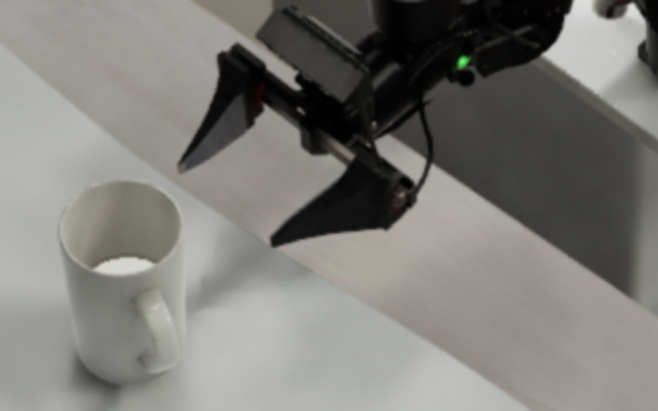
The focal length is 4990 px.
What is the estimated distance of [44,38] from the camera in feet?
11.856

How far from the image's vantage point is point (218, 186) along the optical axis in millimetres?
3526

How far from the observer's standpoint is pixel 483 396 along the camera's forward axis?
10.954 ft

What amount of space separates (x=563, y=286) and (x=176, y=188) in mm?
277

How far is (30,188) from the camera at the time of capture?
3456 mm

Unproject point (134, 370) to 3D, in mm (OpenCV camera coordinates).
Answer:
(-130, 110, 3333)

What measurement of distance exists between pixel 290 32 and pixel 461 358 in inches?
10.84

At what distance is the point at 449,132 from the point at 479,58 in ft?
2.109

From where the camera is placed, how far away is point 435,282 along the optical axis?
347.0 cm

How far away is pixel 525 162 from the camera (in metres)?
3.981

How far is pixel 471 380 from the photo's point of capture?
131.78 inches

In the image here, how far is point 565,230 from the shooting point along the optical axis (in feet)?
13.123

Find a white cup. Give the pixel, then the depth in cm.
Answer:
(122,270), 334.3 cm

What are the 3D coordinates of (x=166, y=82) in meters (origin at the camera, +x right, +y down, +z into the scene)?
(-0.117, -0.088, 3.586)
